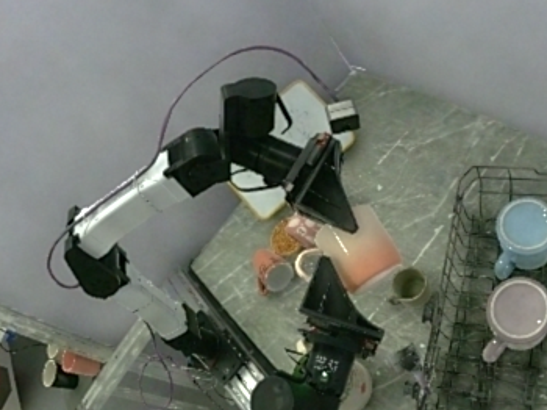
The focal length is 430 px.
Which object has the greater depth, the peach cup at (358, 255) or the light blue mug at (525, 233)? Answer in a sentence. Comparing how far the peach cup at (358, 255) and the light blue mug at (525, 233) are from the camera, the farther is the light blue mug.
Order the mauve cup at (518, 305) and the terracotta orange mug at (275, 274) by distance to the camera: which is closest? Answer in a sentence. In this photo, of the mauve cup at (518, 305) and the terracotta orange mug at (275, 274), the one closer to the camera is the mauve cup.
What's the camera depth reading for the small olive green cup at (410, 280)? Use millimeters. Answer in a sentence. The small olive green cup at (410, 280) appears at a camera distance of 748 millimeters.
